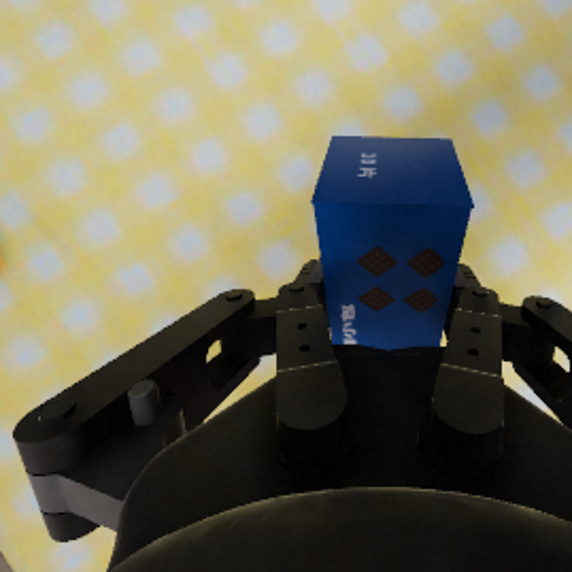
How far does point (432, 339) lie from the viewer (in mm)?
130

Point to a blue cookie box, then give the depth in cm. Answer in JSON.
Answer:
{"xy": [402, 194], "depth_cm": 9.2}

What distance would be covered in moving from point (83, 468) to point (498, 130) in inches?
12.64

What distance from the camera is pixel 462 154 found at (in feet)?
0.849

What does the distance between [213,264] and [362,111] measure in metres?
0.189

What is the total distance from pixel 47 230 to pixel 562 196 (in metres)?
0.456

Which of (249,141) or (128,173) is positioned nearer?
(249,141)

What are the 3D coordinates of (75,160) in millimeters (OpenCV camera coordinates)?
(-174, -121, 360)

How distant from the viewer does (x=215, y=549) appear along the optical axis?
31mm

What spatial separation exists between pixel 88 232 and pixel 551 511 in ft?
1.263

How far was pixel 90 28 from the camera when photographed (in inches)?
13.45

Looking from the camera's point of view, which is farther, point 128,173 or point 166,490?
point 128,173

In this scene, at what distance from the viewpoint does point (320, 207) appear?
97 millimetres

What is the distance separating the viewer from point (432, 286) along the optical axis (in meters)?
0.109

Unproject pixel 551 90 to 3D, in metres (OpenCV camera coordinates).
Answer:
(0.232, -0.172, 0.228)

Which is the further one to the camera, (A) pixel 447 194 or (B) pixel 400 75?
(B) pixel 400 75

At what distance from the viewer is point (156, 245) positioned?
34.9cm

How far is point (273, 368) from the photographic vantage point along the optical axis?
33.3 centimetres
